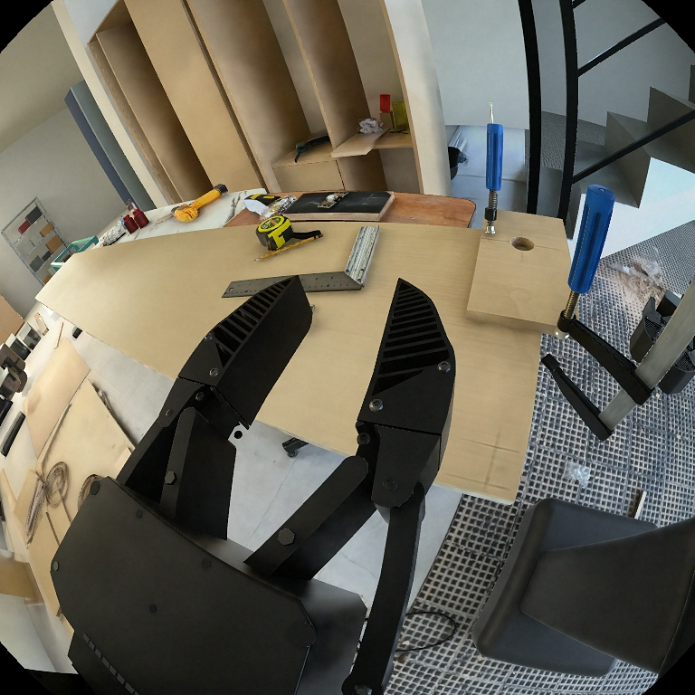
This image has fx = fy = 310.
From where the picture was taken, the steel try square at x=355, y=276 is about 445 mm away.
From where the picture was taken, the yellow tape measure at x=281, y=229 is about 547 mm away.
From where the picture was taken, the light wood panel at x=101, y=461 is about 1306 mm away.
